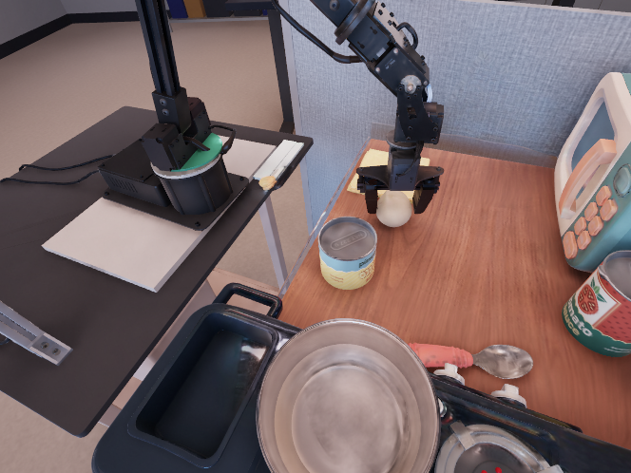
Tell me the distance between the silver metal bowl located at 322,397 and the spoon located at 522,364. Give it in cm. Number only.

19.4

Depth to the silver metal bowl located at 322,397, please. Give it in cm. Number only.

26.9

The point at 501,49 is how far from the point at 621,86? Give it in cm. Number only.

18.0

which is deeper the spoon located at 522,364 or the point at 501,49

point at 501,49

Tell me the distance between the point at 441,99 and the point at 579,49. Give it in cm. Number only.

19.9

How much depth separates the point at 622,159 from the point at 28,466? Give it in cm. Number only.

61.8

